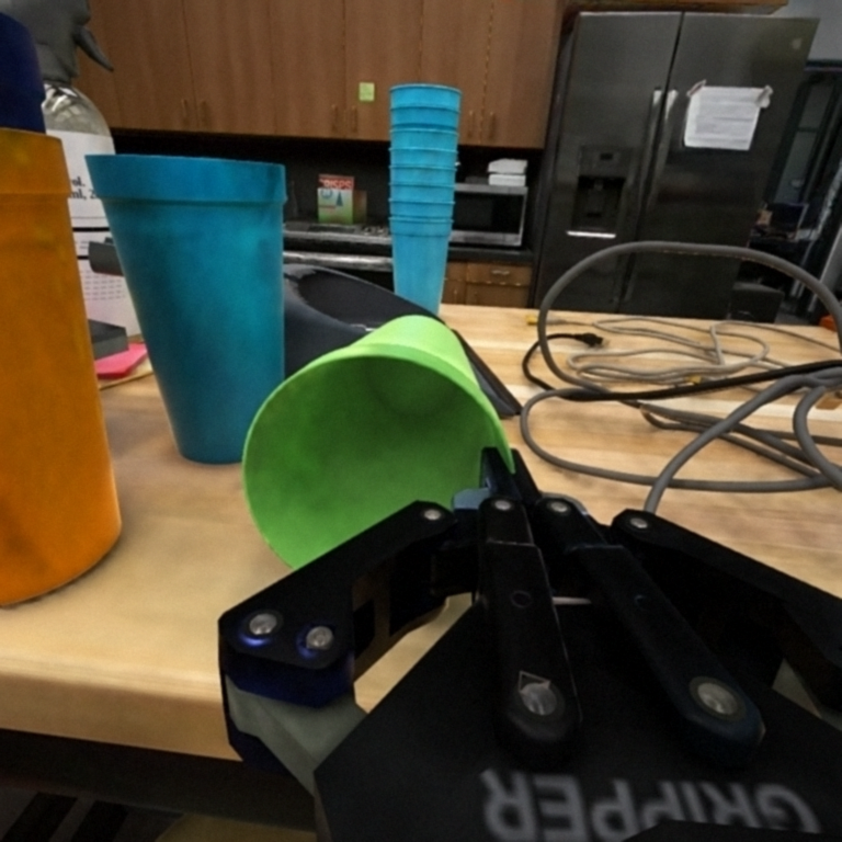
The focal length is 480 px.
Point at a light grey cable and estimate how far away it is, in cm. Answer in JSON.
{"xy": [693, 377], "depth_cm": 38.5}
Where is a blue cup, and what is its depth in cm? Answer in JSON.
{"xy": [222, 366], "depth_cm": 24.0}
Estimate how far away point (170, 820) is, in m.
0.92
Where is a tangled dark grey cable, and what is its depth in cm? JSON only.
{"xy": [827, 387], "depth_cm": 22.9}
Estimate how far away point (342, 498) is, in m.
0.20
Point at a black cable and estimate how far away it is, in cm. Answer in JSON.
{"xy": [615, 397], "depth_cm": 30.5}
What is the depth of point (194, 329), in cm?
22.8
